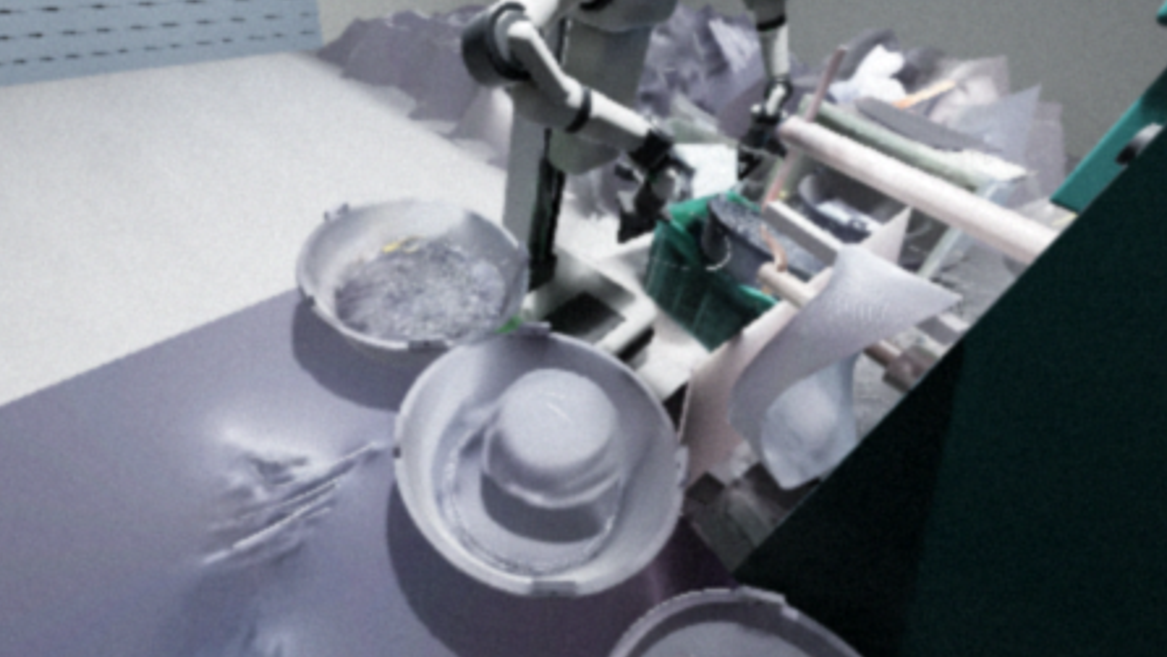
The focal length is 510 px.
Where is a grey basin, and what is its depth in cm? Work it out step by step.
Pixel: (639, 540)
Edge pixels: (435, 361), (643, 569)
Size in pixels = sqrt((643 - 435)**2 + (569 - 361)**2) = 294 px
True size ~ 38.9 cm
Depth = focal length * true size / size in pixels = 510 * 38.9 / 294 = 67.5 cm
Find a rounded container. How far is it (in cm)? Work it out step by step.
Pixel: (587, 472)
Edge pixels: (484, 438), (624, 438)
Size in pixels = 624 - 484 = 140 px
True size ~ 20.9 cm
Depth = focal length * true size / size in pixels = 510 * 20.9 / 140 = 76.1 cm
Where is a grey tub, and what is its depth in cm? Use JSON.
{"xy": [349, 231], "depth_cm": 97.9}
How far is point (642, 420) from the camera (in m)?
0.783
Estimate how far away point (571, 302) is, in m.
1.393
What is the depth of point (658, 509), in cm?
67.9
